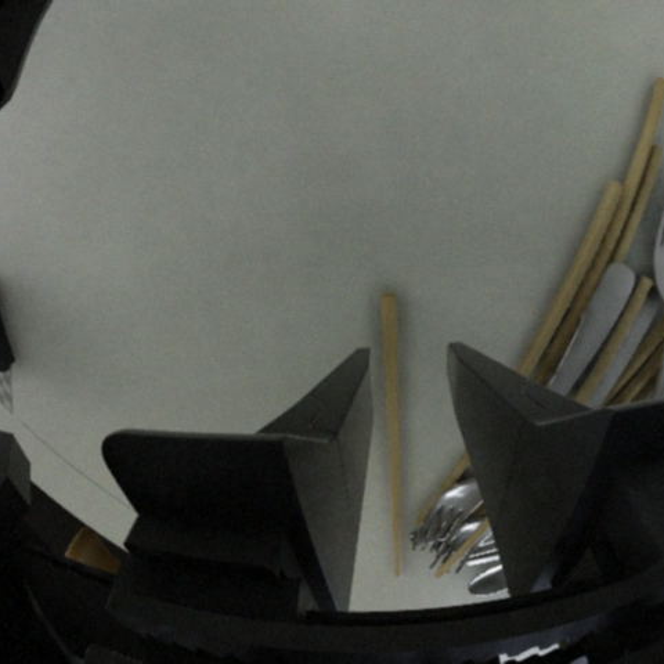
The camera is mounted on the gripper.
Work out how far the silver utensil at column 587, row 331 is from the camera's viewpoint.
[1] 1.7in
[2] 5.3in
[3] 3.6in
[4] 2.5in
2
The point at column 118, row 538 closer than 8.5in to the fingertips?
[1] Yes
[2] No
2
Compute the distance along the gripper's forward axis from the finger tips to the chopstick at column 389, row 307.
[1] 0.6in
[2] 1.2in
[3] 0.3in
[4] 2.4in
2
is the silver utensil at column 587, row 331 more right than the gripper fingers
[1] No
[2] Yes
2
